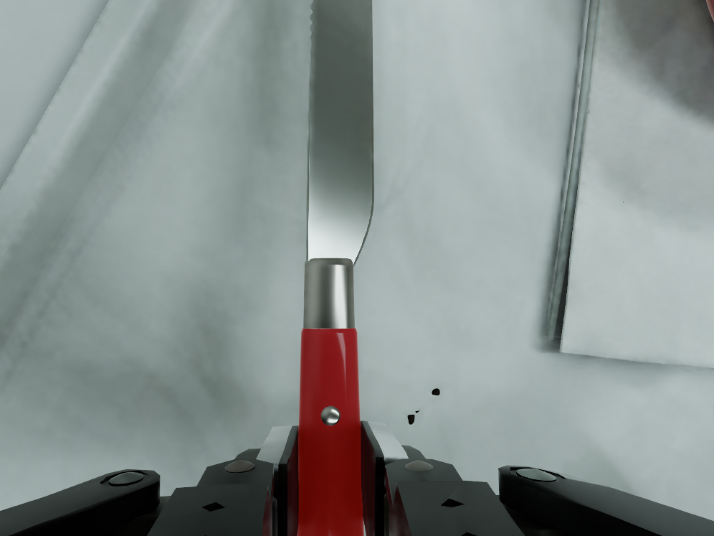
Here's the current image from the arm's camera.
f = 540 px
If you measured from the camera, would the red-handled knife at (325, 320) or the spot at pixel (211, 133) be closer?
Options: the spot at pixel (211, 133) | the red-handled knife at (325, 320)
the red-handled knife at (325, 320)
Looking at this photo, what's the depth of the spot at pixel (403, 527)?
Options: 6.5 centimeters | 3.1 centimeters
6.5 centimeters
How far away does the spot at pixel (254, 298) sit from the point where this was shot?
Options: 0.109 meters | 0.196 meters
0.196 meters
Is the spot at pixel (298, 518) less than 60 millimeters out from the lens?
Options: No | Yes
No
